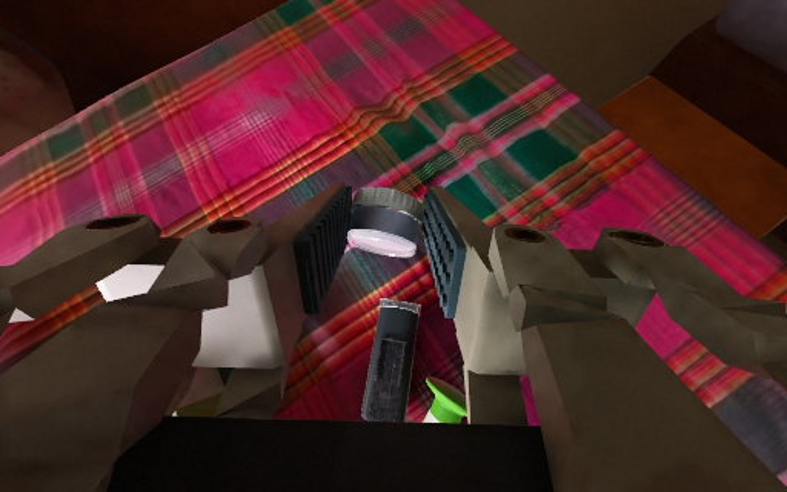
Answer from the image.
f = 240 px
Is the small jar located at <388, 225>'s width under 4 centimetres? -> Yep.
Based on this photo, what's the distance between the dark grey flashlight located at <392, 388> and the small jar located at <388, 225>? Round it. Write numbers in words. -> Eleven centimetres.
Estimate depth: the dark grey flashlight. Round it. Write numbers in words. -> Fourteen centimetres.
